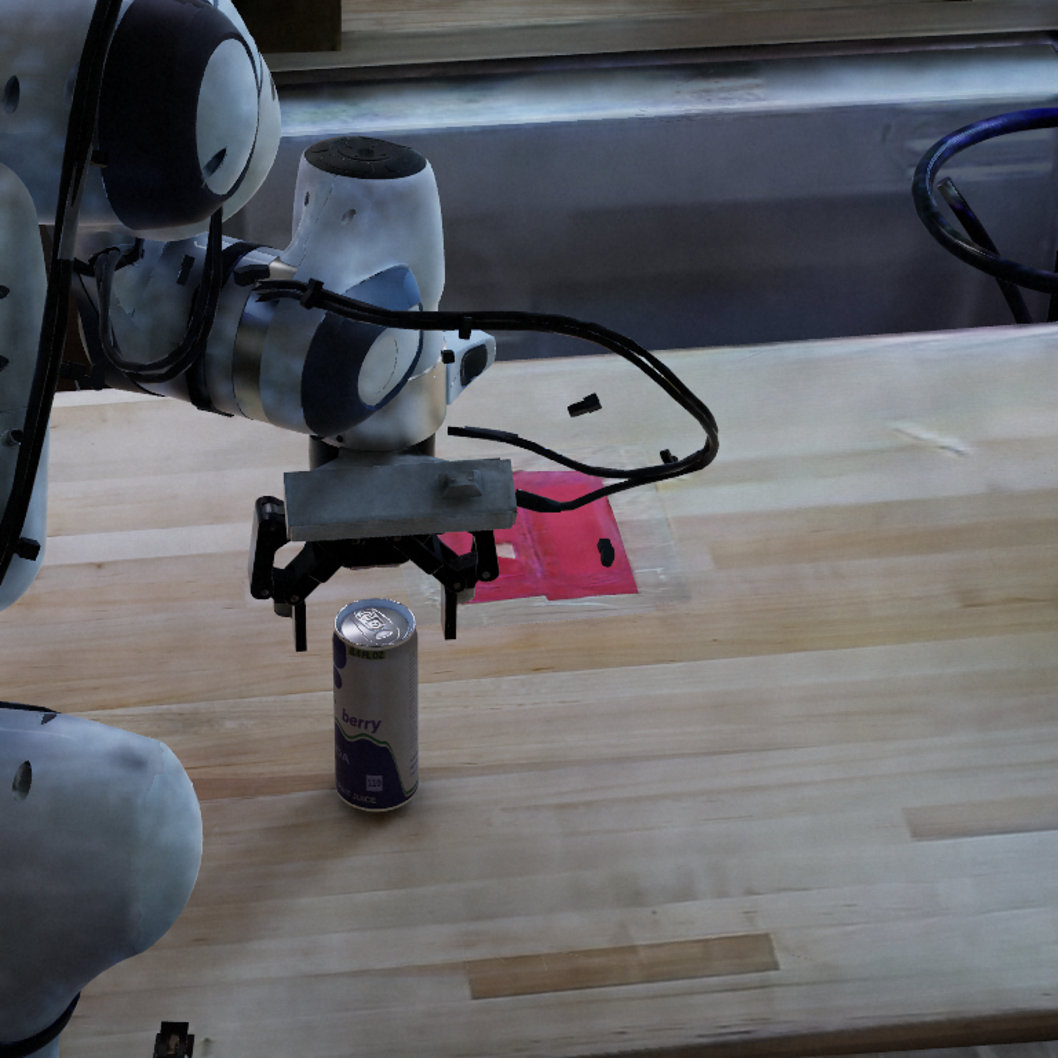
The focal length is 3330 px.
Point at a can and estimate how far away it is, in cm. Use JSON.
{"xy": [390, 667], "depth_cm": 204.5}
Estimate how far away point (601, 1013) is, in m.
1.97
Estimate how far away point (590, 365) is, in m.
2.55
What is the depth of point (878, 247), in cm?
315.3
